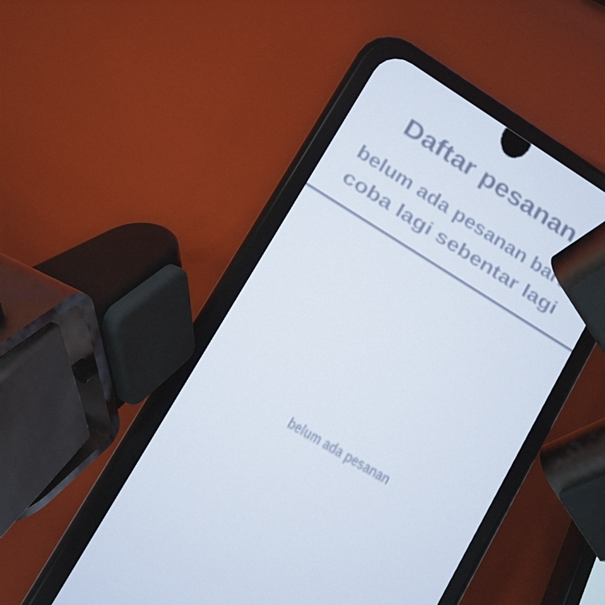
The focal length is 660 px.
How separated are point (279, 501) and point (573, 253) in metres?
0.075

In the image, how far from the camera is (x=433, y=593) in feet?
0.456

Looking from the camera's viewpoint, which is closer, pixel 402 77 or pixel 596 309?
pixel 596 309

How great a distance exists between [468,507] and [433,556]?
13 mm

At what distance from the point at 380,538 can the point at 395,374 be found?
0.112 feet

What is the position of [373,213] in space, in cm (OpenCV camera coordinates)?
(1.5, -1.9, 14.0)

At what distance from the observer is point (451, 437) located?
5.54 inches

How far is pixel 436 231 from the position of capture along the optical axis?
0.142 metres

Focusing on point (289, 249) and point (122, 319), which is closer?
point (122, 319)

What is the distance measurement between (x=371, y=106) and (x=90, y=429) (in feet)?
0.285

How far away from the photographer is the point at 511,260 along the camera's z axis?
0.145m

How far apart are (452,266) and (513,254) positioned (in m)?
0.014

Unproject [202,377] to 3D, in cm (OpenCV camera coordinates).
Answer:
(-2.0, 1.5, 13.4)

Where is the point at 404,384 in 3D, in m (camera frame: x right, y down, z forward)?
(0.022, 0.017, 0.140)

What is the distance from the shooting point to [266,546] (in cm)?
13.4

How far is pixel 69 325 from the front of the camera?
0.347ft

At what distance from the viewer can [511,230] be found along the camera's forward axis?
0.145 meters

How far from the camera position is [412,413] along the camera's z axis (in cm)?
14.0

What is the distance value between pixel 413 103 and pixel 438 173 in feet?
0.053

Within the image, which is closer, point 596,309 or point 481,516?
point 596,309

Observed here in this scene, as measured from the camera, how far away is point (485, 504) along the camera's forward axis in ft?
0.464
